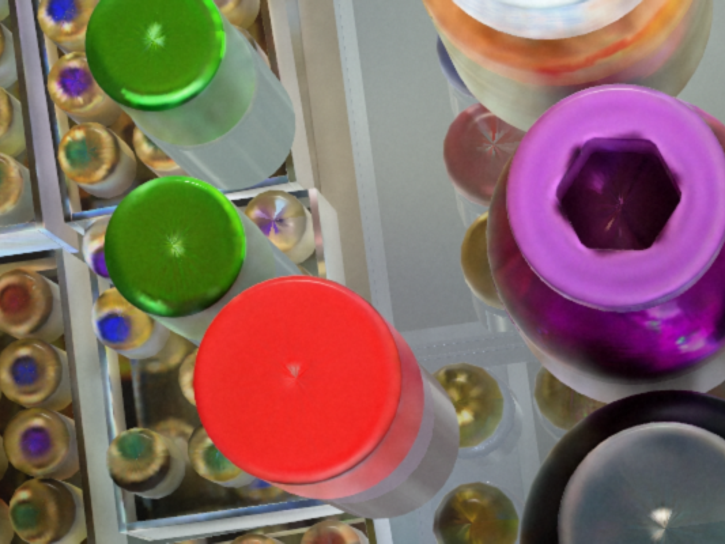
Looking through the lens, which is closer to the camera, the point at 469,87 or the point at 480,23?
the point at 480,23

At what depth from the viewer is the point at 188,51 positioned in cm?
61.6

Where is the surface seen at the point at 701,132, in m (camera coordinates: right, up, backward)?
(0.057, 0.024, -0.583)

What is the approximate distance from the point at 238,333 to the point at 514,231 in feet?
0.165

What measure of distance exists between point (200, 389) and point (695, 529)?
87mm

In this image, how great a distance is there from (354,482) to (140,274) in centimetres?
5.6

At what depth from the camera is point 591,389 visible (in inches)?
26.07

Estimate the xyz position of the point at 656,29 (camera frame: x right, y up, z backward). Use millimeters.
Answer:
(53, 44, -620)

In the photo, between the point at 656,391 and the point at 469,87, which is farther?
the point at 469,87

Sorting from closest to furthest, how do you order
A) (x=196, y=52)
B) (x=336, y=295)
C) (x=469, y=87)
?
(x=336, y=295), (x=196, y=52), (x=469, y=87)

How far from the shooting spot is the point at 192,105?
0.620 m

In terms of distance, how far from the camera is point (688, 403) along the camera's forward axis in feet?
2.042

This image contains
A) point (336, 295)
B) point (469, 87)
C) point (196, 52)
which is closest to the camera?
point (336, 295)

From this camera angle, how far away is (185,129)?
63.7 cm

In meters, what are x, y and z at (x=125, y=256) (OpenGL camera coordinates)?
(-0.042, 0.003, -0.612)

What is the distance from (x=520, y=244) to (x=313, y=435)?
4.9 centimetres

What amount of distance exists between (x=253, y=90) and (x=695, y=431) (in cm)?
12.0

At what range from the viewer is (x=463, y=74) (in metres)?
0.675

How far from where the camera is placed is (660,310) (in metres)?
0.607

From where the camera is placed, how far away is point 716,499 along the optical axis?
1.909 feet

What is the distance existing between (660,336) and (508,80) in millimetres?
59

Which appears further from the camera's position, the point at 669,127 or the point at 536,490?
the point at 536,490

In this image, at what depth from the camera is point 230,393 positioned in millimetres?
575
